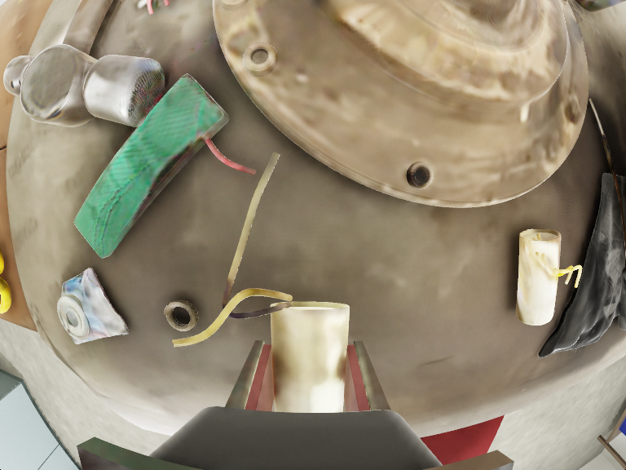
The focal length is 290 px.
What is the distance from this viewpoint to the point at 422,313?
14.7 centimetres

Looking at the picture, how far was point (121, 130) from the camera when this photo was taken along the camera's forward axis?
12.9 centimetres

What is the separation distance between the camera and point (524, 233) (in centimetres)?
13.6

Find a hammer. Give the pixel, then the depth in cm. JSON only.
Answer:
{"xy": [126, 89], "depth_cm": 9.6}

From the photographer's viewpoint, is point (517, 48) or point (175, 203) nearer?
point (517, 48)

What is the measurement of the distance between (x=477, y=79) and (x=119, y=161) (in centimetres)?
16.9

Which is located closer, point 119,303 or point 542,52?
point 542,52

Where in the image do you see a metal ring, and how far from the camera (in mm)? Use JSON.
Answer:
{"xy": [186, 303], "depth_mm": 138}

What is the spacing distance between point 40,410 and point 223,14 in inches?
77.89

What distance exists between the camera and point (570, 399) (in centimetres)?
80.1

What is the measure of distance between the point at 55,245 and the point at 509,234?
293 mm

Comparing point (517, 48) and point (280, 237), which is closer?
point (517, 48)

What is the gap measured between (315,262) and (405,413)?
13.2 centimetres

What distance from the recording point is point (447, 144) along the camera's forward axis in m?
0.102

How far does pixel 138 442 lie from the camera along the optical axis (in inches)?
32.44

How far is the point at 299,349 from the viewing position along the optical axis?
0.090m

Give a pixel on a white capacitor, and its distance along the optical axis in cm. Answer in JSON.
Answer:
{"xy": [300, 356], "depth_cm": 9.0}

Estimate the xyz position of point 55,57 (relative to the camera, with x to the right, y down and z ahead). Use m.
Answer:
(-0.140, -0.096, 0.088)

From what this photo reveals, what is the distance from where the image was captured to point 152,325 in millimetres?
150

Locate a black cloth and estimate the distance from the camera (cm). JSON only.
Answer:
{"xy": [583, 314], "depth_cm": 13.9}

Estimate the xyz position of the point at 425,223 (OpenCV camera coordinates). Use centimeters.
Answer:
(5.7, -0.6, 13.8)
